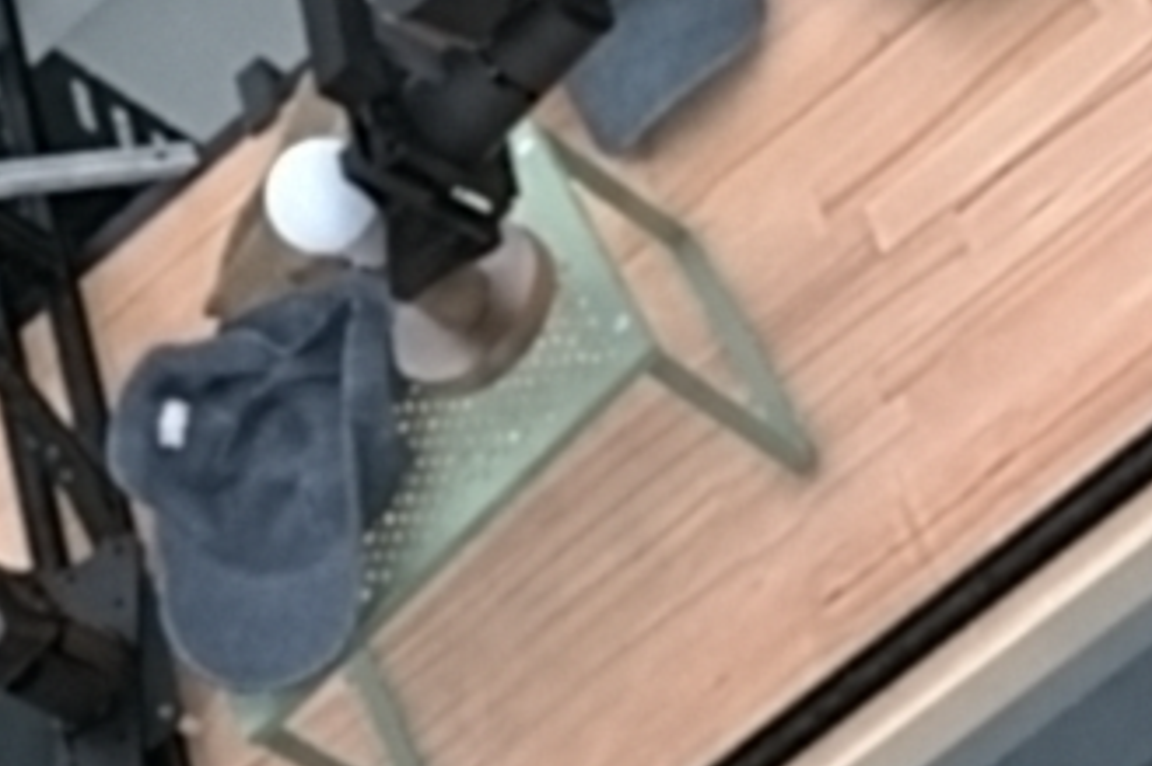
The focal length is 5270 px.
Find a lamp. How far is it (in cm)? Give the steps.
Location: (474, 344)
Opposite edges: (410, 376), (552, 258)
Size in the image = √((552 − 410)² + (376 − 258)²) = 185 px
True size ≈ 9.9 cm
Depth = focal length × true size ÷ size in the image = 5270 × 9.9 ÷ 185 = 282.0 cm
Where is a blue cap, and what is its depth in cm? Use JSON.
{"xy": [253, 424], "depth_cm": 298.3}
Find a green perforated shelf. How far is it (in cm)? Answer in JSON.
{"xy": [533, 145], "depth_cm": 295.5}
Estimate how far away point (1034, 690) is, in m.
3.936
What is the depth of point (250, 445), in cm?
298.3
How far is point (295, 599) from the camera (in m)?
2.884
